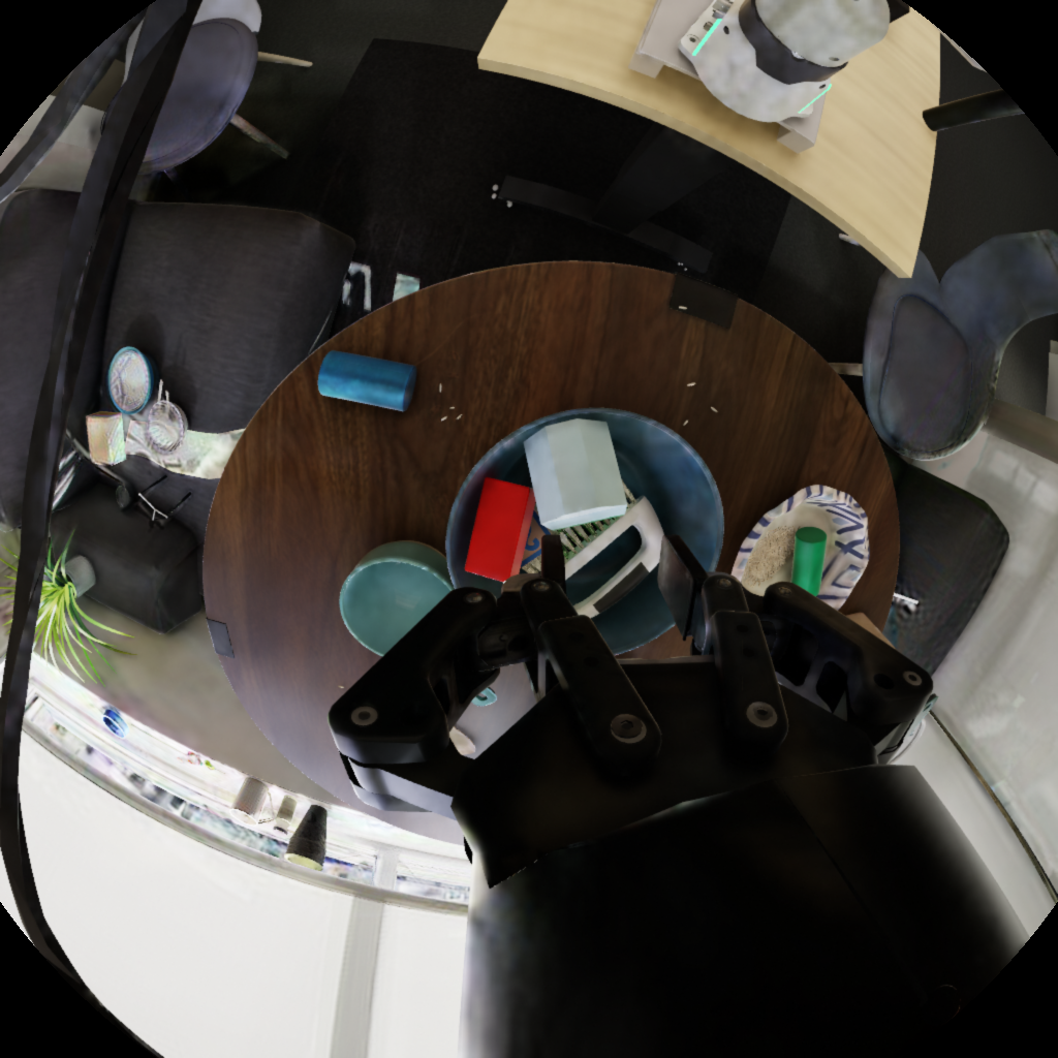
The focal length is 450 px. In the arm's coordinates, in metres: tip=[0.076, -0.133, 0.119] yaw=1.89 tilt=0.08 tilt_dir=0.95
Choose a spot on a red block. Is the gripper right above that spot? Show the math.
Red block: at (503, 528)
Where the gripper would land: (583, 491)
Gap right in the image ≈ -0.043 m
Gap up in the image ≈ -0.032 m
Image right, in the arm's axes = (cos(yaw), sin(yaw)) = (cos(1.89), sin(1.89)) = (-0.314, 0.949)
Image up, in the arm's axes = (-sin(yaw), cos(yaw)) = (-0.949, -0.314)
Move = gap right × image right + gap up × image up = -0.043 × (-0.314, 0.949) + (-0.032) × (-0.949, -0.314) = (0.044, -0.031) m
New position = tip + move = (0.076, -0.133) + (0.044, -0.031) = (0.120, -0.164) m
Distance to move = √(0.044² + (-0.031)²) = 0.054 m
Lined up (within 0.02 m)? 0.054 ≥ 0.02, so no
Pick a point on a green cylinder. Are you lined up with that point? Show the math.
Green cylinder: at (812, 558)
Where the gripper would land: (583, 491)
Gap right in the image ≈ 0.210 m
Gap up in the image ≈ -0.082 m
Image right, in the arm's axes = (cos(yaw), sin(yaw)) = (cos(1.89), sin(1.89)) = (-0.314, 0.949)
Image up, in the arm's axes = (-sin(yaw), cos(yaw)) = (-0.949, -0.314)
Move = gap right × image right + gap up × image up = 0.210 × (-0.314, 0.949) + (-0.082) × (-0.949, -0.314) = (0.012, 0.225) m
New position = tip + move = (0.076, -0.133) + (0.012, 0.225) = (0.088, 0.092) m
Distance to move = √(0.012² + 0.225²) = 0.225 m
Lined up (within 0.02 m)? 0.225 ≥ 0.02, so no
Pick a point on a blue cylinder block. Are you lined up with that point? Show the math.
Blue cylinder block: at (370, 386)
Where the gripper would land: (583, 491)
Gap right in the image ≈ -0.125 m
Gap up in the image ≈ 0.053 m
Image right, in the arm's axes = (cos(yaw), sin(yaw)) = (cos(1.89), sin(1.89)) = (-0.314, 0.949)
Image up, in the arm's axes = (-sin(yaw), cos(yaw)) = (-0.949, -0.314)
Move = gap right × image right + gap up × image up = -0.125 × (-0.314, 0.949) + 0.053 × (-0.949, -0.314) = (-0.011, -0.135) m
New position = tip + move = (0.076, -0.133) + (-0.011, -0.135) = (0.065, -0.268) m
Distance to move = √((-0.011)² + (-0.135)²) = 0.135 m
Lined up (within 0.02 m)? 0.135 ≥ 0.02, so no
